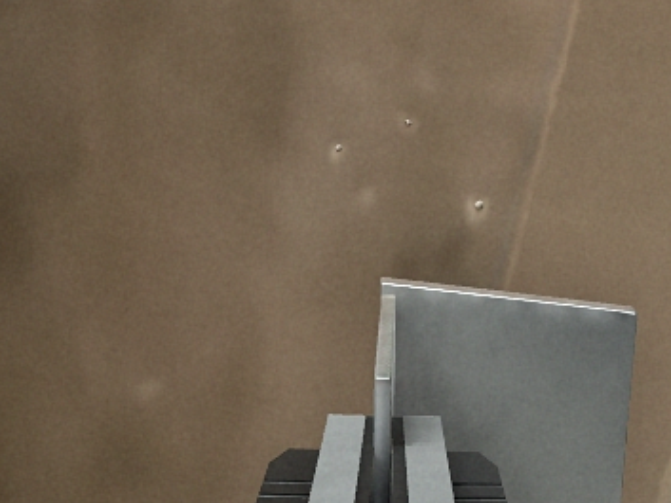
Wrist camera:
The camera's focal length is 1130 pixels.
**How far does the point at (12, 253) lie from the point of view of this shot?
[A] 15.8 cm [B] 31.5 cm [C] 22.3 cm [D] 44.4 cm**
[C] 22.3 cm

**I'm checking: the point at (172, 185) further than 9 cm from the camera?
[A] No [B] Yes**
[B] Yes

**Check whether the distance from the camera to the point at (257, 481) exceeds 31 cm.
[A] No [B] Yes**
[A] No

**Find the distance between the point at (183, 118) and the camera.
[A] 78.4 cm [B] 149.4 cm [C] 21.6 cm [D] 41.2 cm**
[C] 21.6 cm

**Is the point at (396, 2) less than 30 cm out from the lens?
[A] Yes [B] No**
[A] Yes

**What's the depth to the point at (48, 331)?
[A] 22.6 cm [B] 4.8 cm [C] 10.4 cm [D] 2.2 cm**
[A] 22.6 cm

**What is the depth value of the point at (548, 65)?
[A] 30.7 cm [B] 21.0 cm**
[B] 21.0 cm

